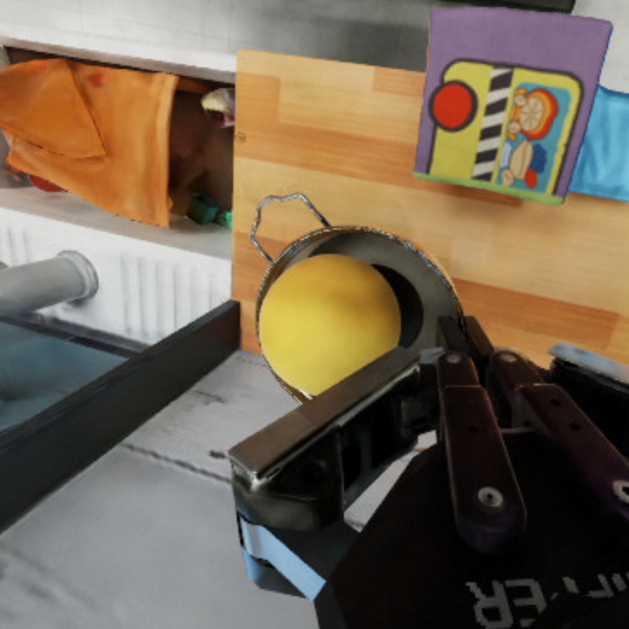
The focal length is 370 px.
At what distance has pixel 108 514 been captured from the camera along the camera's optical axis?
0.236 meters

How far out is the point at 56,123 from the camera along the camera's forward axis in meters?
0.375

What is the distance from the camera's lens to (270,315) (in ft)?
0.496

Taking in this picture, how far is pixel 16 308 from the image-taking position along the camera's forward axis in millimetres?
372

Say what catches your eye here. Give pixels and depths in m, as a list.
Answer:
- faucet (9,285): 0.364 m
- toy cube (498,73): 0.136 m
- orange cloth (97,118): 0.377 m

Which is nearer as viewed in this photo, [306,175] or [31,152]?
[306,175]

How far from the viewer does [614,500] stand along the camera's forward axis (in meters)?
0.057

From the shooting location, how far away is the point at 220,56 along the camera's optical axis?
28.8cm

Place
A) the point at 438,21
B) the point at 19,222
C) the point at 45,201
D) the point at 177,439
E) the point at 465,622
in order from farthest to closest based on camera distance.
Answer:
the point at 45,201, the point at 19,222, the point at 177,439, the point at 438,21, the point at 465,622

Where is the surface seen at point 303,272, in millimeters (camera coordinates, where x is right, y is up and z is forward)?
(0, 19, 150)

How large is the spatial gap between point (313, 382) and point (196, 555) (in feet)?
0.399

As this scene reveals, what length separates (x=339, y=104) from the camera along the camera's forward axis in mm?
248

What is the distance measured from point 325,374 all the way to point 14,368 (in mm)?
282

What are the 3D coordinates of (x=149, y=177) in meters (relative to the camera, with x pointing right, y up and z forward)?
(-0.130, 0.125, 0.354)

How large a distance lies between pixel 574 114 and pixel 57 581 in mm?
304

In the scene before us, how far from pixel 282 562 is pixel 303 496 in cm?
1.5

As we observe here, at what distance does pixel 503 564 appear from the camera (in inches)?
2.35

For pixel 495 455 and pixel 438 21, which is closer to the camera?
pixel 495 455
